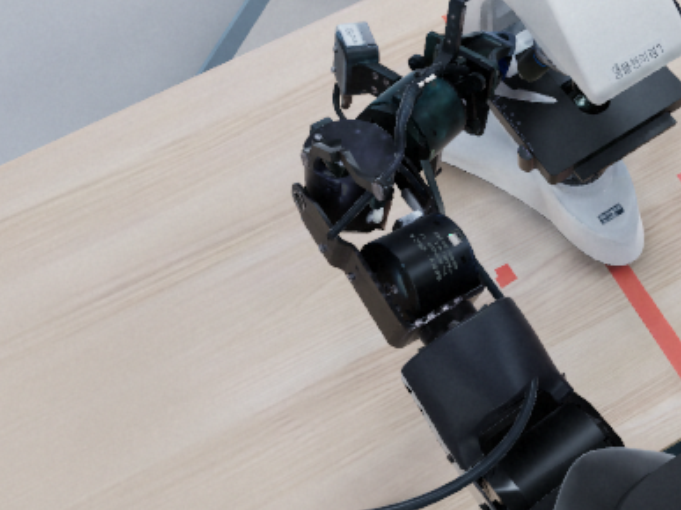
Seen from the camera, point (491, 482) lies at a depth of 0.429m.
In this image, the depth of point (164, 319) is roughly 0.843m.
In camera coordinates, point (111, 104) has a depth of 1.612m.
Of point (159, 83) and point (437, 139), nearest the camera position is point (437, 139).
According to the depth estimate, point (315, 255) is 0.834m from the camera.
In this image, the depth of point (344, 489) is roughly 0.743m.
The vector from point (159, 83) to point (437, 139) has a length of 1.298m.
